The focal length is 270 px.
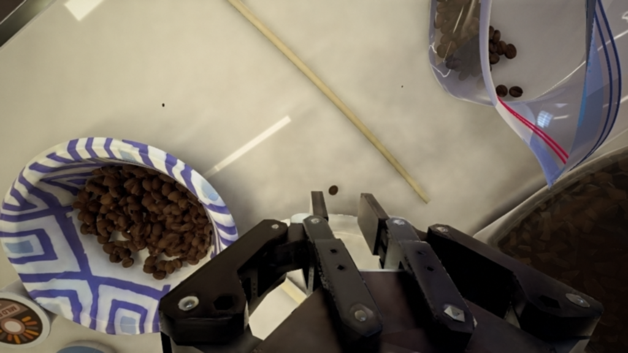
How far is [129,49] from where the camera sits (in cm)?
17.6

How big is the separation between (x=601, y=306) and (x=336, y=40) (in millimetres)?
183

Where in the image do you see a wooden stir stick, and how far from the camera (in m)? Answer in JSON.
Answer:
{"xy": [293, 58], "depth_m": 0.182}

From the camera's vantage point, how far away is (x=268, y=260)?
11.9 centimetres

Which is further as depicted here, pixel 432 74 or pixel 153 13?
pixel 432 74

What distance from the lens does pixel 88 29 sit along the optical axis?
17.0 centimetres

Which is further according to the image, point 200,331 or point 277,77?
point 277,77

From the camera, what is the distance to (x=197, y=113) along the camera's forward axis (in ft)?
0.630

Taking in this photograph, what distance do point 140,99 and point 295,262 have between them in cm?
16.2

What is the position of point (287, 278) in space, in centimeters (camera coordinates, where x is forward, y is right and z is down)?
(24.0, -2.4, 9.2)

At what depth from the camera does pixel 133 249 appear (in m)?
0.211

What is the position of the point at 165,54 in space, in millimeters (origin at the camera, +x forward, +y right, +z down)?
(178, -99, -82)

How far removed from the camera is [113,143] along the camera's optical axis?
157mm

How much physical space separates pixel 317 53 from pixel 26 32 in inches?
7.33

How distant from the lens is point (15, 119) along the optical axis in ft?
0.607

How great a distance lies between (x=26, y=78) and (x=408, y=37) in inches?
10.21

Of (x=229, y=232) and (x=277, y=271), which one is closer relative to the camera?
(x=277, y=271)

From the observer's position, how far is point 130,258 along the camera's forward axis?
0.713 ft
